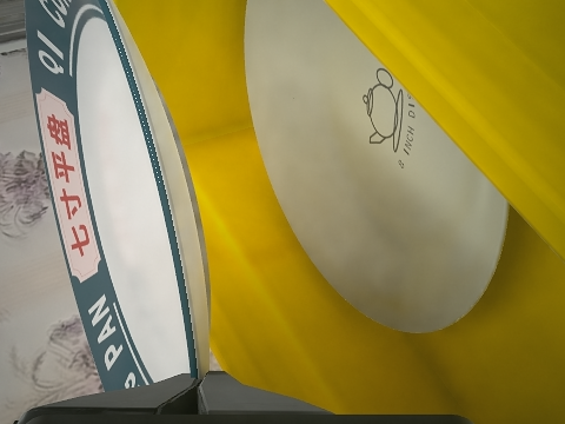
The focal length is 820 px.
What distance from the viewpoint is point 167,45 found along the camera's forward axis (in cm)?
44.2

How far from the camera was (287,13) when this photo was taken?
1.378ft

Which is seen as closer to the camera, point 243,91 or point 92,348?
point 92,348

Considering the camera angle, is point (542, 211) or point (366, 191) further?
point (366, 191)

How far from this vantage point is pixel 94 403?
13.3 centimetres

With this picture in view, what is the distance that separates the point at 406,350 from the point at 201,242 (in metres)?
0.236

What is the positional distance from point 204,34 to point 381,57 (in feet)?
0.803

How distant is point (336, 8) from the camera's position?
233 mm

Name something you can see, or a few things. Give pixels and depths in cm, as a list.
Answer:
- white plate (132, 265): 29.4 cm

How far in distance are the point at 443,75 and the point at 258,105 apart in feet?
0.857

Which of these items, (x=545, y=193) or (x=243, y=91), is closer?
(x=545, y=193)

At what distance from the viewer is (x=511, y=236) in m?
0.346

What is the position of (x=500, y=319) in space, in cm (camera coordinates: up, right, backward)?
(-4.7, 9.6, -36.8)

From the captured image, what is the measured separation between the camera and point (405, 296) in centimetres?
39.1

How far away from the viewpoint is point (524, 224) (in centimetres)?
33.7

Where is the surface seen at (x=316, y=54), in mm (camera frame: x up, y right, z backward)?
(81, 17, -426)

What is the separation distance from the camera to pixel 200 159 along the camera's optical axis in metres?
0.502

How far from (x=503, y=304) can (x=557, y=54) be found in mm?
153
